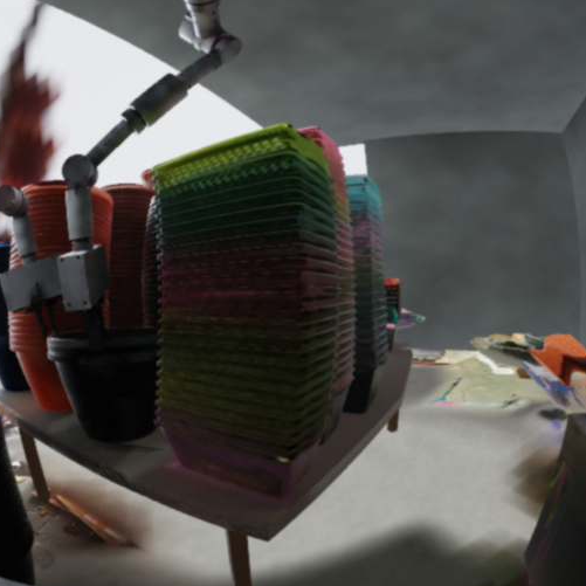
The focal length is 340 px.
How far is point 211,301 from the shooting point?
18.45 inches

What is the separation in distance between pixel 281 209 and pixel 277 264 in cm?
7.1

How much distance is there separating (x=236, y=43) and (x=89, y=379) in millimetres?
690

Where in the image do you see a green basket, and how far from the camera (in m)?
(294, 131), 0.415 m

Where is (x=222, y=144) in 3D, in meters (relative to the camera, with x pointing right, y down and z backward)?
(-0.097, -0.214, -0.444)

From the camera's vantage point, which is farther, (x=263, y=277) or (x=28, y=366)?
(x=28, y=366)

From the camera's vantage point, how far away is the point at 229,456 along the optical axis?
0.450 metres

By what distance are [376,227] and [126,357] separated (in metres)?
0.627

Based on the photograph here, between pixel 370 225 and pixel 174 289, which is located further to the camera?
pixel 370 225

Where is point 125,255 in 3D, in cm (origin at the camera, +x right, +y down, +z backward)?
(-51.9, -12.3, -95.8)

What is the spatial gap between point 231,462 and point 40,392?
61.2 cm

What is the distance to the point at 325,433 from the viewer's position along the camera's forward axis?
611 millimetres

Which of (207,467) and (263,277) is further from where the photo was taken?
(207,467)

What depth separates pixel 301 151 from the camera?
437mm

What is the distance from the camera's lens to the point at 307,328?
1.352 ft

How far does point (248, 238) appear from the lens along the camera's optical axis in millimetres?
445

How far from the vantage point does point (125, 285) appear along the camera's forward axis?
0.956m

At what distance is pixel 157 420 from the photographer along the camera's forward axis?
509 millimetres
